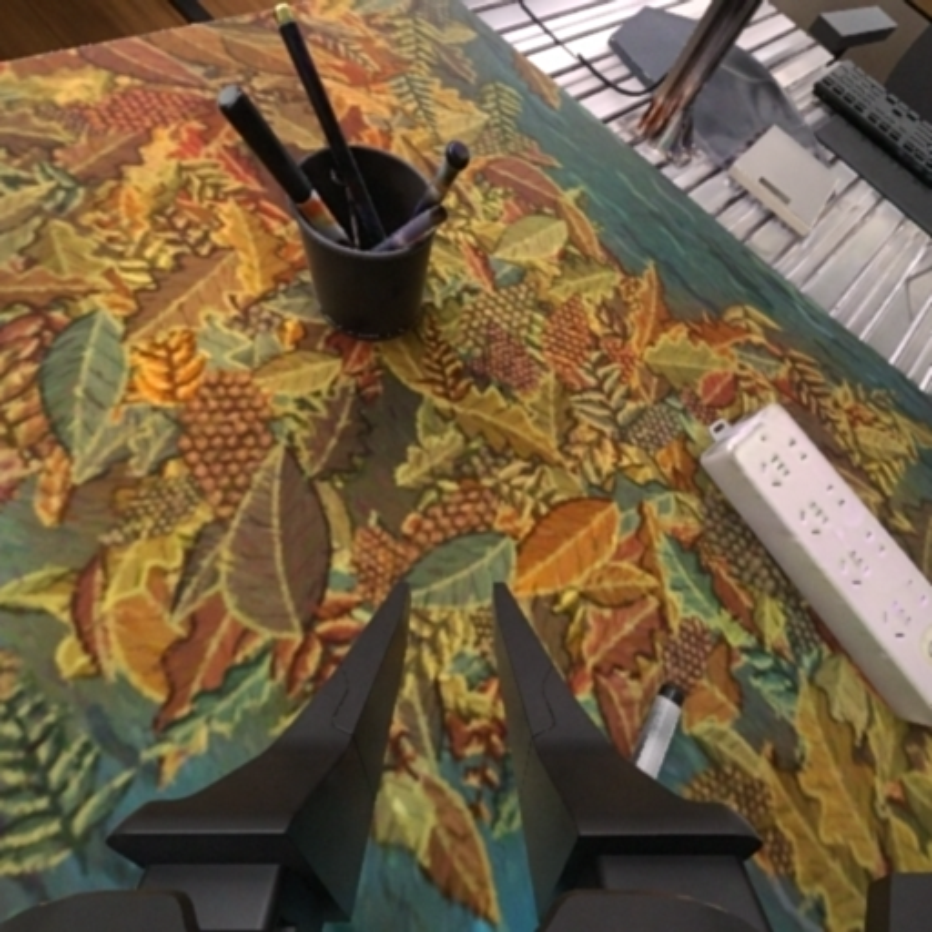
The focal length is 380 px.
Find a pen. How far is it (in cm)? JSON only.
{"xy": [457, 161], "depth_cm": 16.7}
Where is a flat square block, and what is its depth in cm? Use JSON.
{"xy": [800, 195], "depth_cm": 43.6}
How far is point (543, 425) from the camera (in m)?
0.288
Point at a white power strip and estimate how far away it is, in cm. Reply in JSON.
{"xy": [849, 548], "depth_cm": 27.6}
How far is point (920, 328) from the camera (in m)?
0.429
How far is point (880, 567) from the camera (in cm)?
27.7
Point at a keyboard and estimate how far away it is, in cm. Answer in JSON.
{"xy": [887, 117], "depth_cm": 53.5}
